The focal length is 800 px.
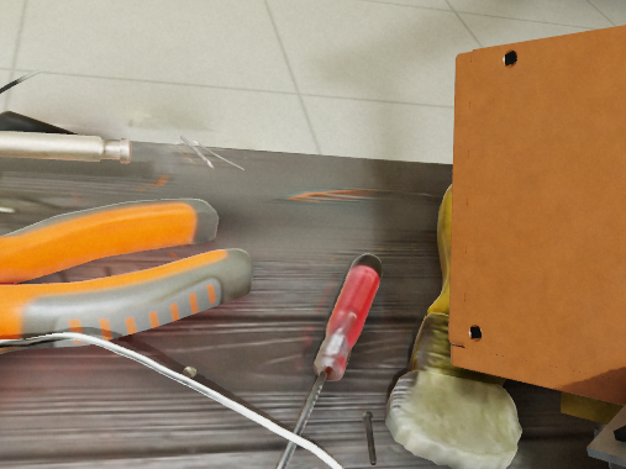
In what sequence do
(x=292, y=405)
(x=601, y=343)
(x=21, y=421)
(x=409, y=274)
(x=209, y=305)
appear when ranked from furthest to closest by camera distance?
(x=409, y=274), (x=209, y=305), (x=292, y=405), (x=21, y=421), (x=601, y=343)

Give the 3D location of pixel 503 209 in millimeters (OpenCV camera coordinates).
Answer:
(50, -7, 207)

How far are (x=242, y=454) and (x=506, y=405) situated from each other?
11.0 cm

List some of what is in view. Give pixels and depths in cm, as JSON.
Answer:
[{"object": "red screwdriver", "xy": [359, 277], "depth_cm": 36.5}]

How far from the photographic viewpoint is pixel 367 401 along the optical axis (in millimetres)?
327

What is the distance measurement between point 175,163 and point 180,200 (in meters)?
0.059

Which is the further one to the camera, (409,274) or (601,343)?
(409,274)

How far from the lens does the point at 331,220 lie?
420 millimetres

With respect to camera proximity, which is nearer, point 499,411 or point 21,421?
point 21,421

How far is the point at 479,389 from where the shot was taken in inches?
12.95

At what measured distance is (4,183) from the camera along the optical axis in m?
0.390

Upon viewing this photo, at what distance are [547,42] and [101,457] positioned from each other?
20.2cm

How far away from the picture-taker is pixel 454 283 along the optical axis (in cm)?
22.0

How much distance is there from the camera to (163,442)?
0.292m

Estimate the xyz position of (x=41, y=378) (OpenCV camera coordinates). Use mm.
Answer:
(-103, 54, 304)

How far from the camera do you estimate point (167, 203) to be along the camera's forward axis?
1.229 feet

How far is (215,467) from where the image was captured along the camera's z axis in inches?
11.35

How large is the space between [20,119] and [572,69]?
3.061ft
